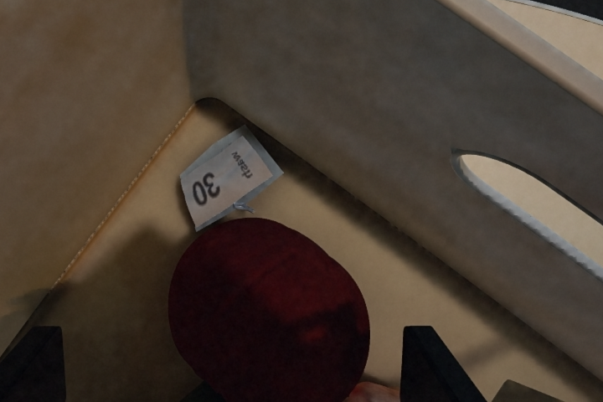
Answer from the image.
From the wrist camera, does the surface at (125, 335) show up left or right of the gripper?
Left.
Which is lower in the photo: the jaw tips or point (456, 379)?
Point (456, 379).
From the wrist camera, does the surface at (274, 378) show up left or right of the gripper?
Right.
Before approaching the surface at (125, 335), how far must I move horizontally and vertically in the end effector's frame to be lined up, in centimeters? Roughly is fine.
5 cm left and 4 cm down.
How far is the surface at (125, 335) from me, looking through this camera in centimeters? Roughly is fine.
Approximately 23 cm.
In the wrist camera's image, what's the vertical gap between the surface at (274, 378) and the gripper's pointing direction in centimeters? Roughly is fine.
2 cm down.
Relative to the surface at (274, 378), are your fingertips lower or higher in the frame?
Higher.
